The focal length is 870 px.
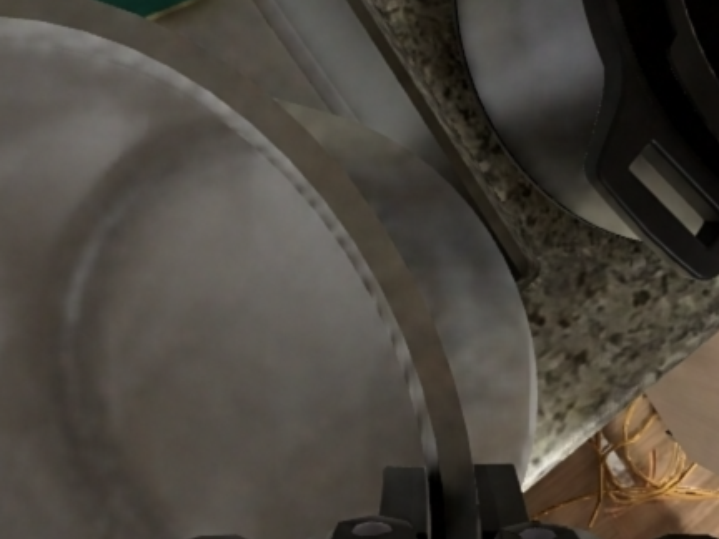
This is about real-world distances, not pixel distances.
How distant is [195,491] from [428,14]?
10.54 inches

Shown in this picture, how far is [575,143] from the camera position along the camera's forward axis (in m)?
0.341

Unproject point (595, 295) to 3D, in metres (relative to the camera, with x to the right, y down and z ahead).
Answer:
(0.133, 0.015, 0.480)

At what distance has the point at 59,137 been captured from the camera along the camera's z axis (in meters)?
0.261

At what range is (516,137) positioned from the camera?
39.2cm

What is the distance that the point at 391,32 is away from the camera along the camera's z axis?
0.456 metres

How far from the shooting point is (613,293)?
482 mm

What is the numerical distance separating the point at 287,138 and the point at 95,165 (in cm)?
15.9

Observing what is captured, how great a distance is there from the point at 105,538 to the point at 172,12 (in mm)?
371

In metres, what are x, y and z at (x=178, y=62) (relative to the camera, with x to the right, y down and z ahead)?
(-0.030, -0.035, 0.156)

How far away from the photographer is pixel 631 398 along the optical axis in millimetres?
489

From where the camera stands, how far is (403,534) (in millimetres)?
114

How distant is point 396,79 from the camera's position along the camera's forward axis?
473mm

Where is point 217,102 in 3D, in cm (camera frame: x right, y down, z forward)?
(-2.4, -2.8, 15.5)

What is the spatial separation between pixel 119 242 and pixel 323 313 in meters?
0.080

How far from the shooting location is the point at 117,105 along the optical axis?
9.89 inches
